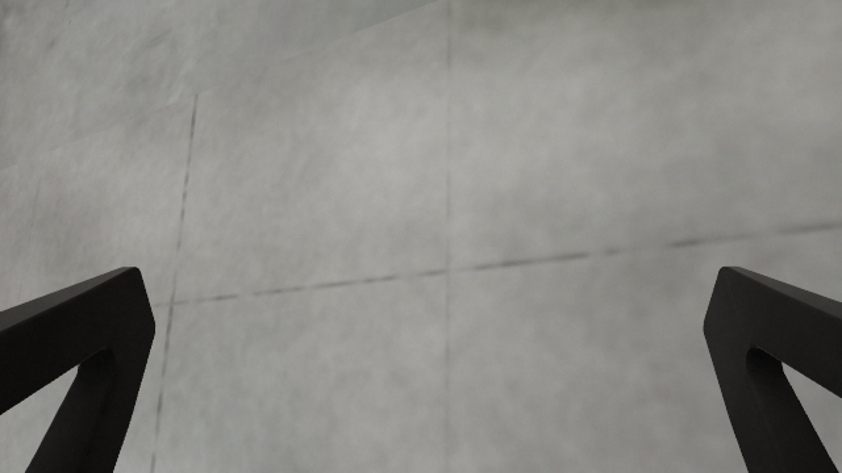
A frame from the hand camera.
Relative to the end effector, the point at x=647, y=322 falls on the right.
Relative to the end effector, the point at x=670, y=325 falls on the right.
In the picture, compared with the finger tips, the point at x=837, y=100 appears higher.
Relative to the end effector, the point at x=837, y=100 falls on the right.
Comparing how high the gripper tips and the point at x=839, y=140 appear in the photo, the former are lower.
